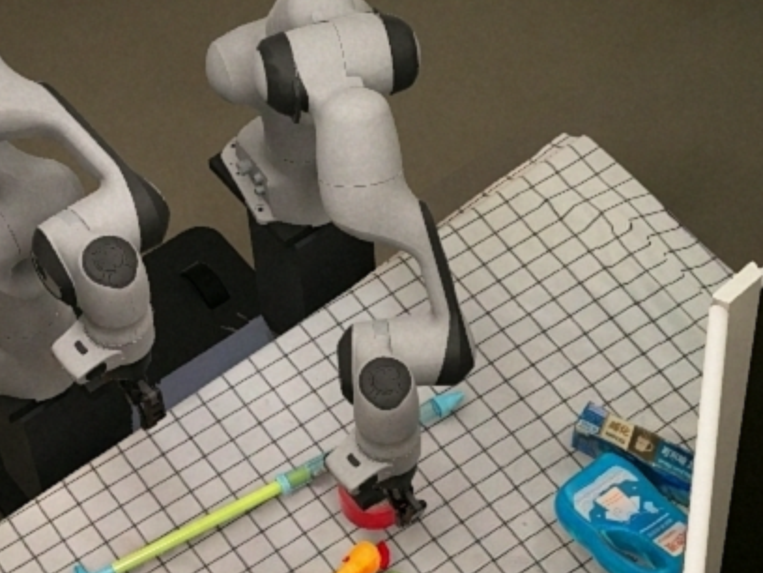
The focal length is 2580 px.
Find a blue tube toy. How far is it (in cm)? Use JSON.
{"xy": [131, 560], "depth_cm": 361.5}
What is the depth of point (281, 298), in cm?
413.1
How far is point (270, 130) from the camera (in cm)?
378.4
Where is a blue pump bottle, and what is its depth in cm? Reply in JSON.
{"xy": [612, 493], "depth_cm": 358.4}
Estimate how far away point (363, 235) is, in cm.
333.9
